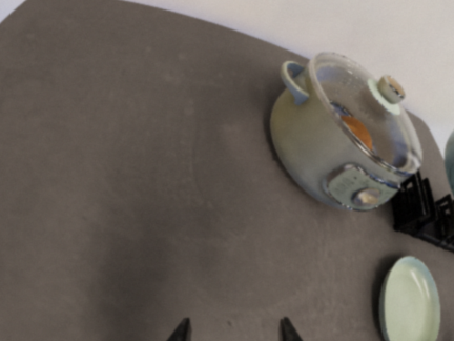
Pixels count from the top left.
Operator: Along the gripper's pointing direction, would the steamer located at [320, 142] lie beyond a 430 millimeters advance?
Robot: Nope
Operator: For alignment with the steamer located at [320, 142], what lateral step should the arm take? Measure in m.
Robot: Looks like 0.100 meters right.
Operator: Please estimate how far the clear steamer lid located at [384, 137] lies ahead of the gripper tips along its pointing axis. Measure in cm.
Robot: Approximately 22.2 centimeters.
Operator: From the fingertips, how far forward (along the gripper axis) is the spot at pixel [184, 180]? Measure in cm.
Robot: 22.7 centimeters in the pointing direction.
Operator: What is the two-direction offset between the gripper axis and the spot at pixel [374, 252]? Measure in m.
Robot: Move the gripper 0.232 meters right and 0.189 meters down.
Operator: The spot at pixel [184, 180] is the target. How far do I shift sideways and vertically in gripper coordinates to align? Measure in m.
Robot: To line the gripper up with the spot at pixel [184, 180] in its own frame, it should move 0.070 meters left and 0.039 meters down.
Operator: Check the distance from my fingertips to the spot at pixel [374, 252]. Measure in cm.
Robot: About 38.8 centimeters from the spot at pixel [374, 252].
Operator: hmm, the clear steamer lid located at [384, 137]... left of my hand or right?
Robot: Right, judging by the image.
